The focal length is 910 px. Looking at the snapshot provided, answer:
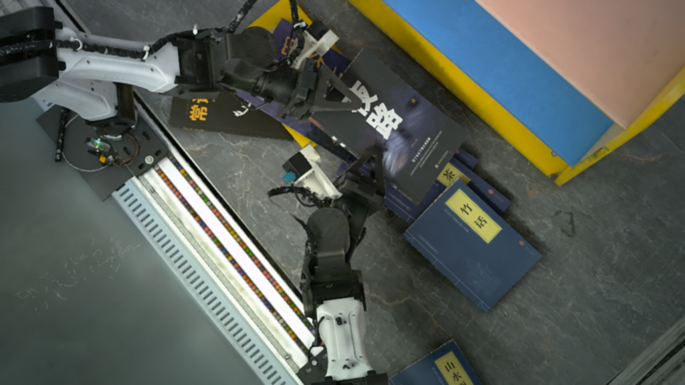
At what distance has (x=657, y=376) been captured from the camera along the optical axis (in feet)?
4.936

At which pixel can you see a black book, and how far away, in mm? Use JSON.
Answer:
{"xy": [400, 113], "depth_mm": 1397}

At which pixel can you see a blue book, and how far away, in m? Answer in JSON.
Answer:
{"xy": [486, 246], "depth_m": 1.461}

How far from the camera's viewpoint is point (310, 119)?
4.456ft

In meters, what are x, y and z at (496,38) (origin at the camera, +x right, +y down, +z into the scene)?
(0.235, -0.235, 1.394)

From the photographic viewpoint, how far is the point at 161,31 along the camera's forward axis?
5.080 feet

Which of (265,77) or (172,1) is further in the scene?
(172,1)

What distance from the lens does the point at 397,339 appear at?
4.831 ft

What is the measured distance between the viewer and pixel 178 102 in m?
1.515

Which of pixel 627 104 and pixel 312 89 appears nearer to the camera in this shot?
pixel 627 104

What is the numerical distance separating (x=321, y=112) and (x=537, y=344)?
20.24 inches

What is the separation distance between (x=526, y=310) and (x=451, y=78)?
0.401 metres

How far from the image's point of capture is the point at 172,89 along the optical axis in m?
1.265

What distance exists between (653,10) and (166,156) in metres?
0.798

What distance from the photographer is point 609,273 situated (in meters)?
1.486

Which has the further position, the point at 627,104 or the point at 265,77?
the point at 265,77

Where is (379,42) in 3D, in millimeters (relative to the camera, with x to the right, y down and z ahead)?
(63, -254, 1542)

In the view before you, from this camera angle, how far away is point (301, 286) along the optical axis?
50.18 inches

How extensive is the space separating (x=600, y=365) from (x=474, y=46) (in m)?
0.549
